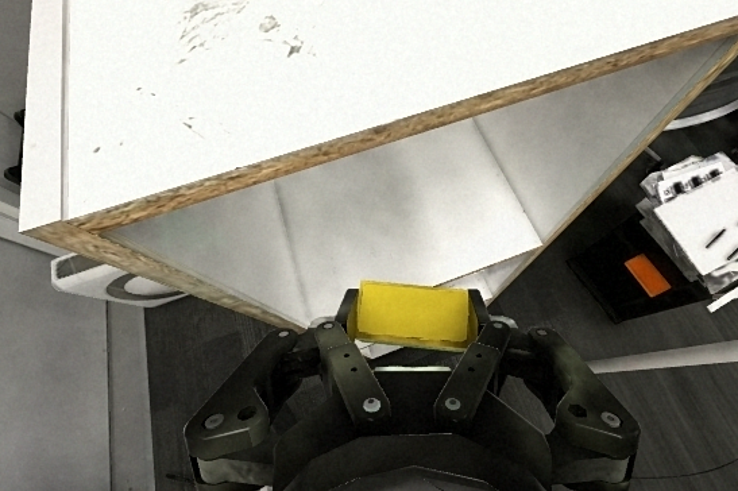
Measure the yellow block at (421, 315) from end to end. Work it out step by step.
Real size: about 6.0 cm
Endpoints: (357, 310), (469, 320)
Size in the image = sqrt((469 - 357)^2 + (320 - 310)^2) = 112 px
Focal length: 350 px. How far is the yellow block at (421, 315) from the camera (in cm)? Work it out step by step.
Distance = focal length * real size / size in the image = 350 * 6.0 / 112 = 18.8 cm
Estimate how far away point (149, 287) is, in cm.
124.0
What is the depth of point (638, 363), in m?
0.820
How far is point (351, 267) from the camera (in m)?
0.418
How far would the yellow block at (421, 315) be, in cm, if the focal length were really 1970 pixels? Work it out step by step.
Distance = focal length * real size / size in the image = 1970 * 6.0 / 112 = 105.5 cm
